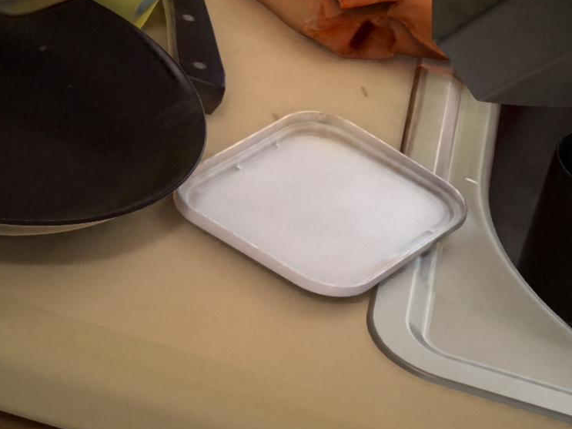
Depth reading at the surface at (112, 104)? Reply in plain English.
119 centimetres or so.

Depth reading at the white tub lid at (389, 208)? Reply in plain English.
118 centimetres or so.

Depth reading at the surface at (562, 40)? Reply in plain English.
93 centimetres or so.

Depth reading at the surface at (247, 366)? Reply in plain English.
107 centimetres or so.

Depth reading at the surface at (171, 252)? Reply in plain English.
112 centimetres or so.

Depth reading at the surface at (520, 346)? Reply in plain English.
113 centimetres or so.

